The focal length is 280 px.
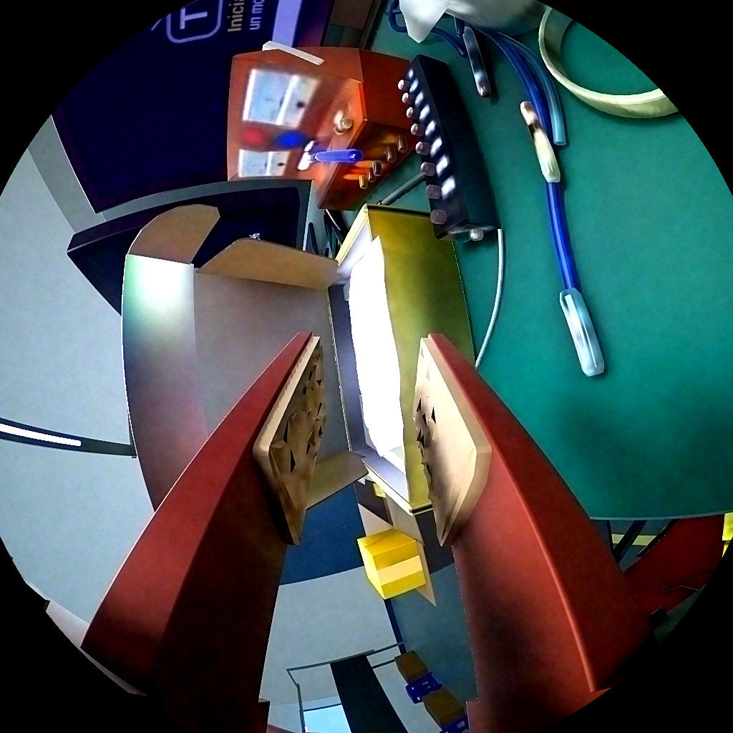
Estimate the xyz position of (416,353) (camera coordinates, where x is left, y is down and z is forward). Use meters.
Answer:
(-0.032, -0.008, 0.173)

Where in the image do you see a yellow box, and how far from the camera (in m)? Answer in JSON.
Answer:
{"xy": [386, 543], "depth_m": 0.878}

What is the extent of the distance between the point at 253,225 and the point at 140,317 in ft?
1.223

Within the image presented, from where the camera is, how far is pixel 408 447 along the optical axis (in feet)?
0.557

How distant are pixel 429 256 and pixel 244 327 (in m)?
0.166

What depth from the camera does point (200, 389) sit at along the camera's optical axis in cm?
19.1

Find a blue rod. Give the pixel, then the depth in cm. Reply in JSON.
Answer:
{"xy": [333, 157], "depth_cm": 20.4}

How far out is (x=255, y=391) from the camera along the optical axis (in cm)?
3.8

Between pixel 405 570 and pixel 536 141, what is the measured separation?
3.589 ft

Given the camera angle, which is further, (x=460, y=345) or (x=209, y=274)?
(x=209, y=274)

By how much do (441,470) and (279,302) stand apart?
0.847ft

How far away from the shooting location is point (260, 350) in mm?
242

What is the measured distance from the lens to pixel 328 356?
0.314 meters

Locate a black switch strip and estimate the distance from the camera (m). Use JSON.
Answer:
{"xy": [458, 159], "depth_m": 0.127}

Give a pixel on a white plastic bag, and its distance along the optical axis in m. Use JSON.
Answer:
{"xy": [371, 318], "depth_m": 0.185}

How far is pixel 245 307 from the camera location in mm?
233

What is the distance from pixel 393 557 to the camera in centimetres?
80.4

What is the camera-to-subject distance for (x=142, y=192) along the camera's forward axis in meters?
0.305

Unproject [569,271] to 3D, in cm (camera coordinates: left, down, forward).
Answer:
(-9.4, -4.4, 10.0)

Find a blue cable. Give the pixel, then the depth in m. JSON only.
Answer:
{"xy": [582, 339], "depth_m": 0.095}

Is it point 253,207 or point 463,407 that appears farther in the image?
point 253,207

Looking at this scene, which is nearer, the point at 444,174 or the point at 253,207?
the point at 444,174
